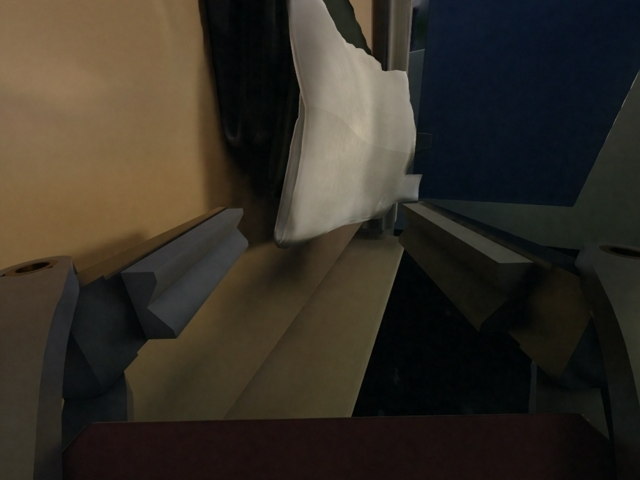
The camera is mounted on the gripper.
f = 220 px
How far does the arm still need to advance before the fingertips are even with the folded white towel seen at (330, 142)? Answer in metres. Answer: 0.028 metres.
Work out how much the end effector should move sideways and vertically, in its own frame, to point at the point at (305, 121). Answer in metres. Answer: Left by 0.009 metres, up by 0.049 metres.
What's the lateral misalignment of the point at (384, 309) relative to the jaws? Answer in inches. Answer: Right by 4.7 inches.
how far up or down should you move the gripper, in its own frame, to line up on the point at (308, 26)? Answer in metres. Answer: Up by 0.096 metres.
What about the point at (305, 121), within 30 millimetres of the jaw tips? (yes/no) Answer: No.
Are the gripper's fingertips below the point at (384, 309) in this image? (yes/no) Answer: No.
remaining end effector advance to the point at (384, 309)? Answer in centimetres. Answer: 22.7 centimetres.
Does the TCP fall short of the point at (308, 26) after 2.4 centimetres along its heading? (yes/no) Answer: Yes.
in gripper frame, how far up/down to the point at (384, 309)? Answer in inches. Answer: Down by 9.6 inches.
